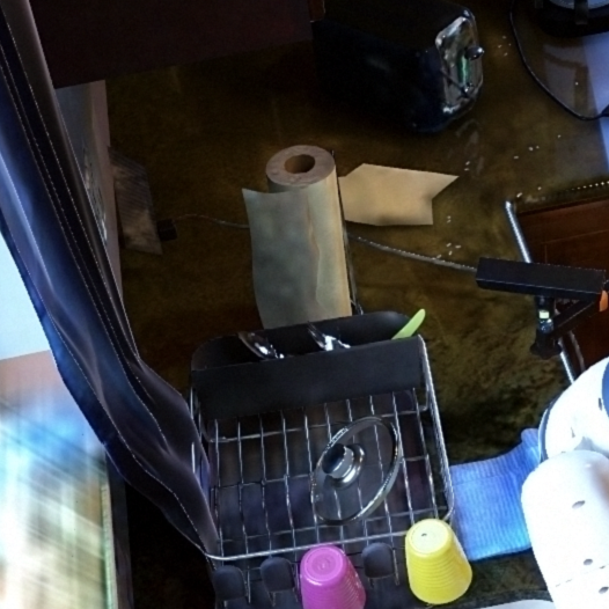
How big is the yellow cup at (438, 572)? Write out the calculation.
Actual size ≈ 10.4 cm
Edge pixels: (417, 522), (450, 600)
Size in the image = sqrt((450 - 417)^2 + (600 - 522)^2) = 85 px
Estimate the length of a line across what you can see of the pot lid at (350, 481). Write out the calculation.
Actual size ≈ 15.3 cm
Edge pixels: (328, 525), (383, 416)
Size in the image = sqrt((383 - 328)^2 + (525 - 416)^2) = 122 px
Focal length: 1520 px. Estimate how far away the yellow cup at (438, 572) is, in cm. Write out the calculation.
Distance from the camera = focal length * actual size / size in the image = 1520 * 10.4 / 85 = 186.0 cm
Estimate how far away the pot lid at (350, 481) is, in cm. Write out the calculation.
Distance from the camera = focal length * actual size / size in the image = 1520 * 15.3 / 122 = 190.6 cm
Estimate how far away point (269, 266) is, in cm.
212.5
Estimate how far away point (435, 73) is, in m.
2.443
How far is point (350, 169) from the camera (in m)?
2.498
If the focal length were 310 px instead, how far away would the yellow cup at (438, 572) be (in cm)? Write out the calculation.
Distance from the camera = focal length * actual size / size in the image = 310 * 10.4 / 85 = 37.9 cm
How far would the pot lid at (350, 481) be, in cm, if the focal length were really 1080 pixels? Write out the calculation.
Distance from the camera = focal length * actual size / size in the image = 1080 * 15.3 / 122 = 135.4 cm
